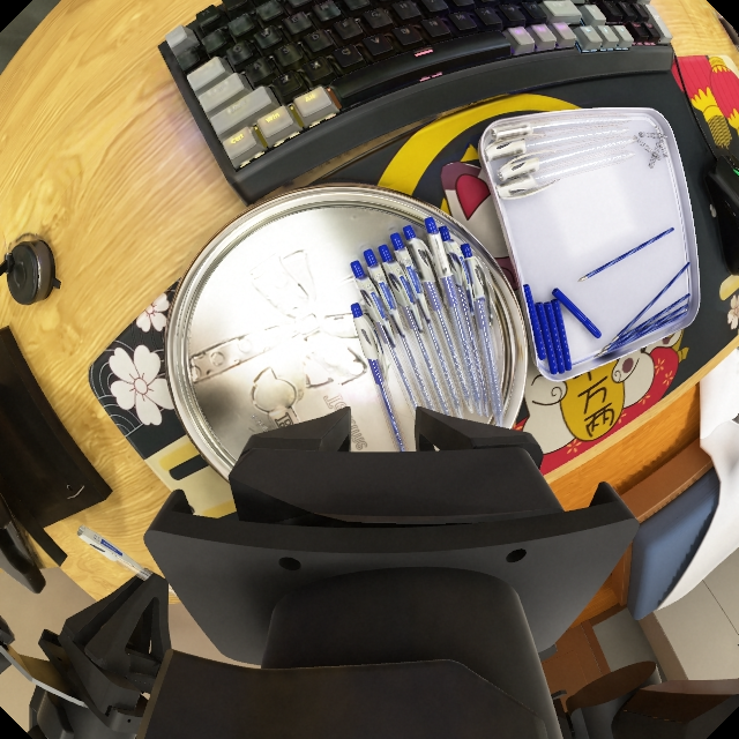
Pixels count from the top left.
Q: what depth is the clear pen barrel at (609, 159) at
A: About 16.6 cm
Q: Could you figure out which of the point at (472, 461) and the point at (247, 413) is farther away?
A: The point at (247, 413)
Q: Find the depth of the point at (359, 344).
A: About 22.7 cm
Q: What's the camera's distance to the point at (386, 433)?
A: About 25.3 cm
Q: Along the viewing direction, how far away is the point at (290, 409)?
A: About 24.5 cm
Q: In the actual world, the point at (290, 409) is how far from the clear pen barrel at (609, 159)?
A: About 29.3 cm
